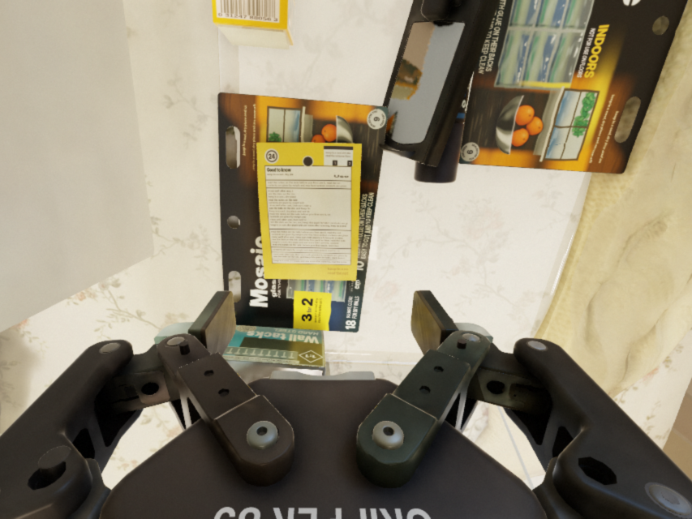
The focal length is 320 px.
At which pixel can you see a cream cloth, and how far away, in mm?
(681,47), 236 mm

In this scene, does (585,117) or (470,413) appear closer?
(470,413)

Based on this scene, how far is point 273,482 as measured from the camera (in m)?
0.06

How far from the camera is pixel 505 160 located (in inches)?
10.53

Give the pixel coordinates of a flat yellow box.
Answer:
(298, 173)

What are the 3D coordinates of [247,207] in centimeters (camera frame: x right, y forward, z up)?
(-8.3, 26.3, 4.4)

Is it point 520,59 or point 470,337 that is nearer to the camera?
point 470,337

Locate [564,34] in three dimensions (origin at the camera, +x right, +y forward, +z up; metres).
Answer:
(0.153, 0.238, 0.159)

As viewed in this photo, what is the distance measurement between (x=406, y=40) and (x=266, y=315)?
0.829ft

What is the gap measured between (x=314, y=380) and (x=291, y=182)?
182 mm

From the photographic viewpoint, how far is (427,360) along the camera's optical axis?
9.1cm

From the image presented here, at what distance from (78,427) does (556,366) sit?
0.13 metres

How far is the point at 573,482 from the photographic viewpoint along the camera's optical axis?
64mm

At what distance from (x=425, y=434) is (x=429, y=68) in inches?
9.37

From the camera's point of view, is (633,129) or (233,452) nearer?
(233,452)

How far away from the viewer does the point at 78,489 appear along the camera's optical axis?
59 millimetres

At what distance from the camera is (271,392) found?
0.275 feet

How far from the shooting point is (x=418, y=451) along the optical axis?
0.211 ft

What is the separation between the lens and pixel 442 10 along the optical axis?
0.21 metres
